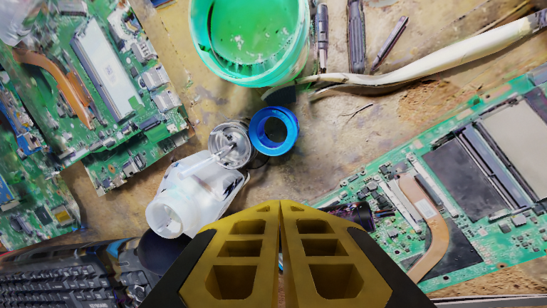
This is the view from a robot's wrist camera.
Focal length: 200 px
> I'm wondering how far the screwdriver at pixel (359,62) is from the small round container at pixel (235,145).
11.6 centimeters
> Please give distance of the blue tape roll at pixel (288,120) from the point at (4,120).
33.1 centimeters
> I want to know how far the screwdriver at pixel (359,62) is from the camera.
14.4 centimeters
